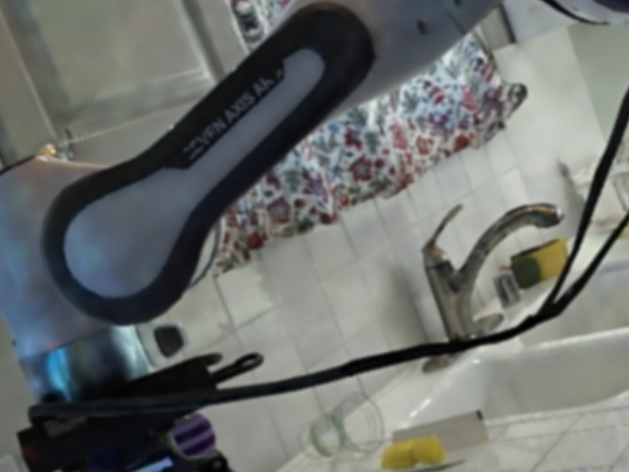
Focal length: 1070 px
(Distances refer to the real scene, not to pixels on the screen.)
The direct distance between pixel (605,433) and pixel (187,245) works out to 0.77 meters.
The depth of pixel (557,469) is 1.22 meters.
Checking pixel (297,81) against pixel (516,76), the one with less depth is pixel (297,81).
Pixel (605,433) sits 1.27 meters from the camera.
